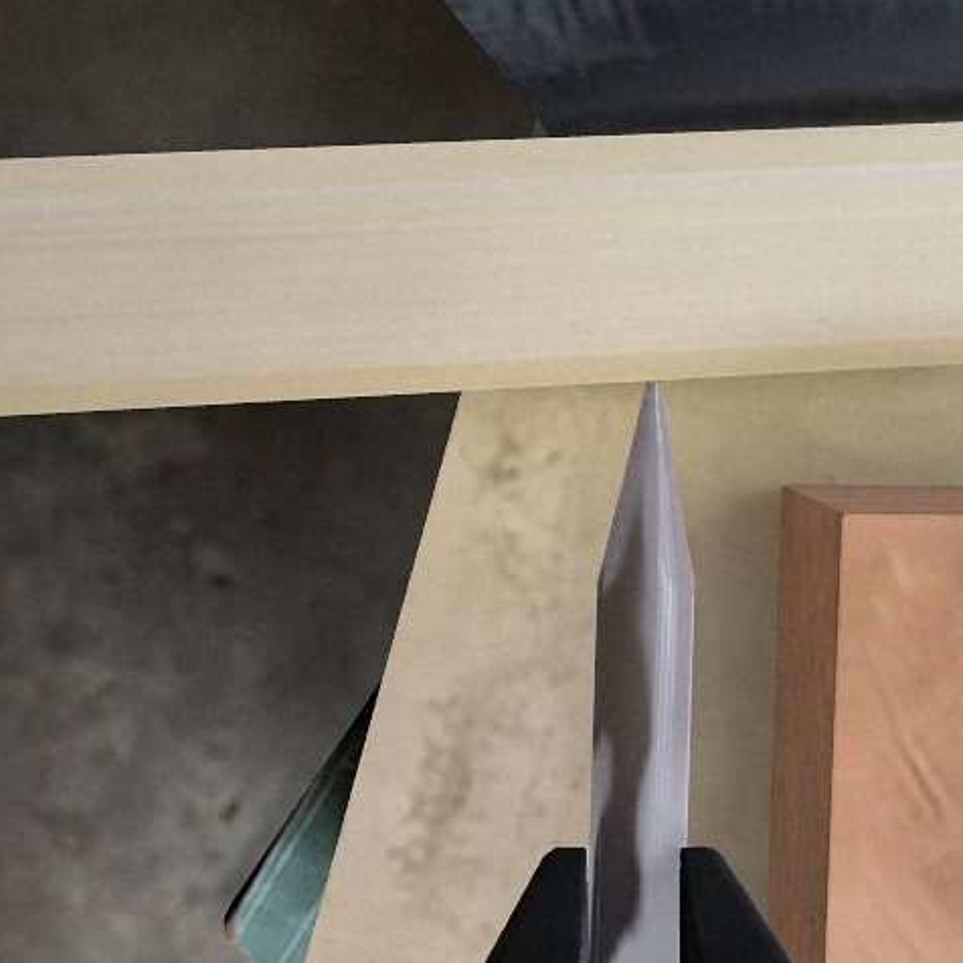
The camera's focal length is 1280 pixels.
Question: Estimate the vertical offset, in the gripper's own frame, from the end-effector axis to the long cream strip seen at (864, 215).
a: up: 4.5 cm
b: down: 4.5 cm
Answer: a: up: 4.5 cm

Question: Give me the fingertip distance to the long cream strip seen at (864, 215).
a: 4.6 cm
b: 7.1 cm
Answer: b: 7.1 cm

